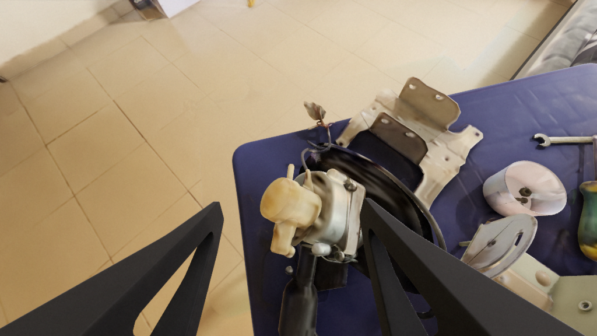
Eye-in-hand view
Operator: For the next grasp on the metal wrench at [543, 139], shift left or shift right?
Robot: Right
Operator: depth of the beige metal bracket at [441, 150]
Robot: 30.6 centimeters
Operator: Does the silver electric motor at [323, 194] lie closer than 5 centimeters to the tips of the claw? True or false?
Robot: False
